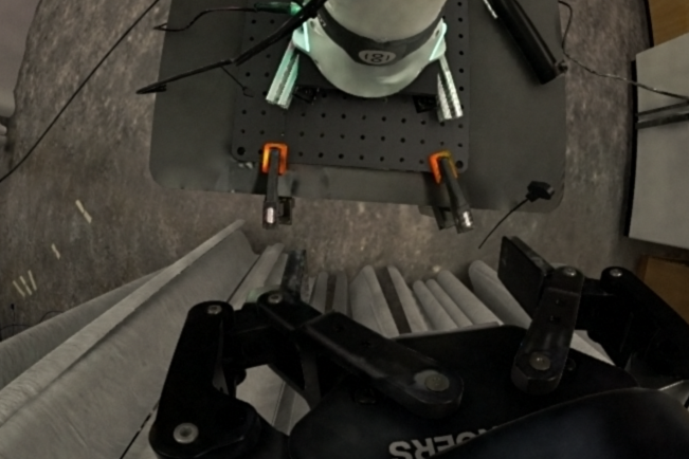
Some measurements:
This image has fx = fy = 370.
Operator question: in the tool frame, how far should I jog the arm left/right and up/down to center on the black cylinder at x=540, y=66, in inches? 10.3 in to the right; 4.9 in up.
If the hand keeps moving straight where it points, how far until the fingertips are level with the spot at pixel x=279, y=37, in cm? 13.2 cm.
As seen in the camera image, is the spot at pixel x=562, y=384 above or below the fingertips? Below.
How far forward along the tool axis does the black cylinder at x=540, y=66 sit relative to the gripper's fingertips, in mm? 312 mm.
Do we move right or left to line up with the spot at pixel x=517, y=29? Right.
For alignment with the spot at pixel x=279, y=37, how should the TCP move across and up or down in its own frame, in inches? 2.7 in to the left; 4.5 in up.
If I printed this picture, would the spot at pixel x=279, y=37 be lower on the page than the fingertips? No.
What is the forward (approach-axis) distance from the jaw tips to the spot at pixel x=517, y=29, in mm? 325 mm.
